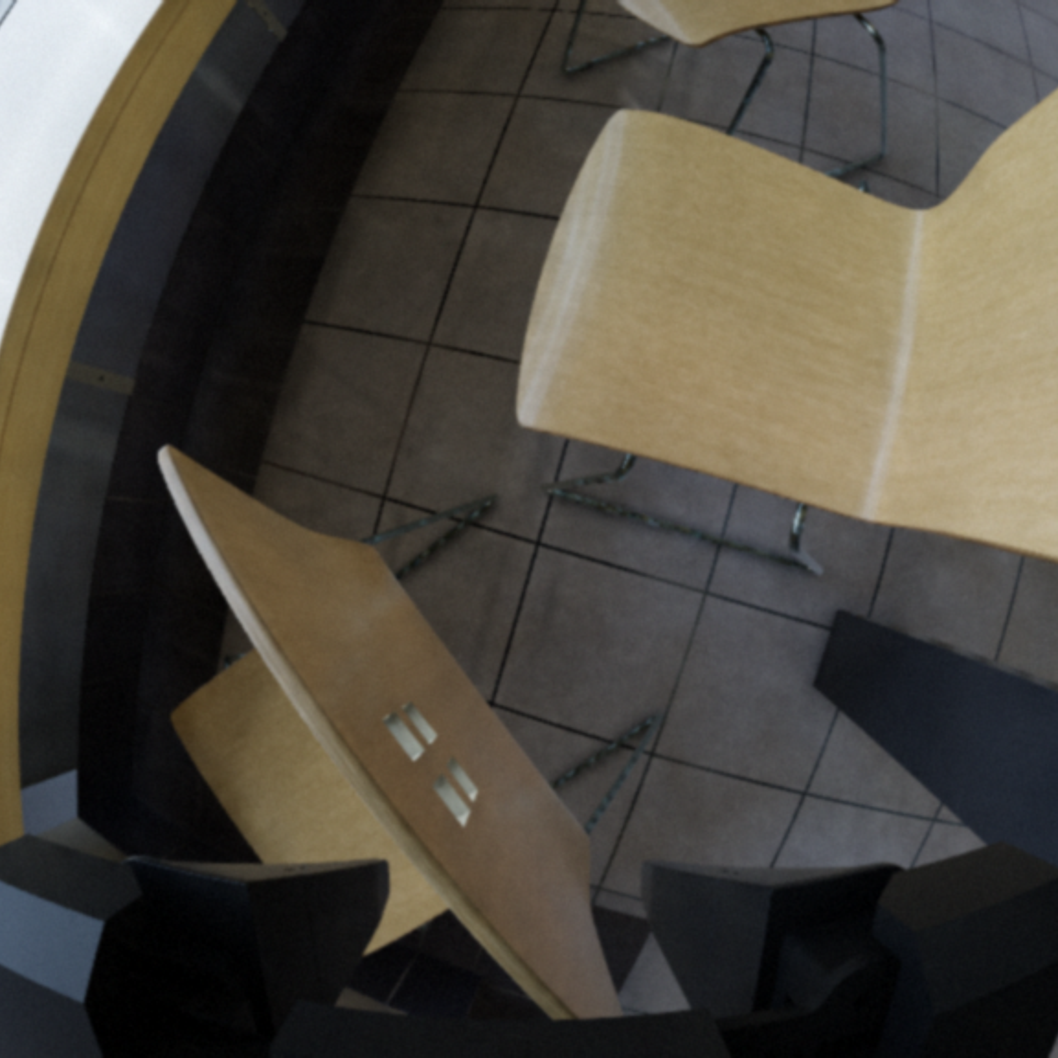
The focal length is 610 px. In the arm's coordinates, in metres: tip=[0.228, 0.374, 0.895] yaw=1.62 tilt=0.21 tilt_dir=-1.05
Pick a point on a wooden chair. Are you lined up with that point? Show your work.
Wooden chair: pixel (327, 693)
Where the gripper would land: (622, 591)
Error right in the image ~ -0.091 m
Error up in the image ~ 0.029 m, ignoring height (the point only appears below the landing spot because of the viewpoint)
Image right, in the arm's axes = (cos(yaw), sin(yaw)) = (cos(1.62), sin(1.62)) = (-0.049, 0.999)
Image up, in the arm's axes = (-sin(yaw), cos(yaw)) = (-0.999, -0.049)
Move = error right * image right + error up * image up = -0.091 * (-0.049, 0.999) + 0.029 * (-0.999, -0.049) = (-0.025, -0.092) m
Target = tip + move = (0.228, 0.374) + (-0.025, -0.092) = (0.203, 0.282) m
Length of the move = sqrt((-0.025)**2 + (-0.092)**2) = 0.095 m
Lined up (within 0.02 m)? 0.095 >= 0.02, so no
